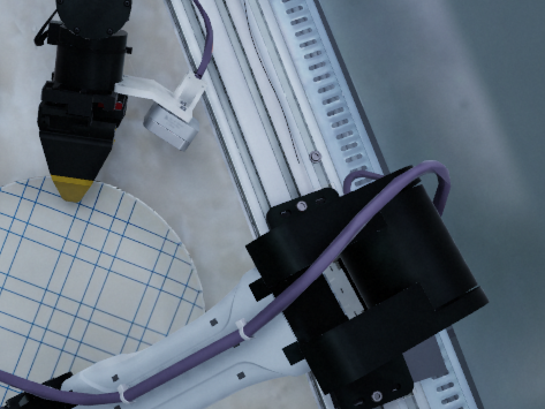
Using depth, how far is the spot at pixel (221, 144) from the spot at pixel (199, 52) (m)?

0.089 m

In this image, which is closer: the spot at pixel (24, 2) or the spot at pixel (297, 341)?

The spot at pixel (297, 341)

Hey, which is nearer the camera, the spot at pixel (15, 46) or the spot at pixel (417, 323)?

The spot at pixel (417, 323)

Work out which of the spot at pixel (93, 134) and the spot at pixel (221, 144) is closer to the camera.

The spot at pixel (93, 134)

Depth to the spot at pixel (199, 52), please. In m, please.

1.058 m

Could you tell me how far apart the spot at pixel (417, 323) and the spot at pixel (15, 46) really are (m)?

0.572 m

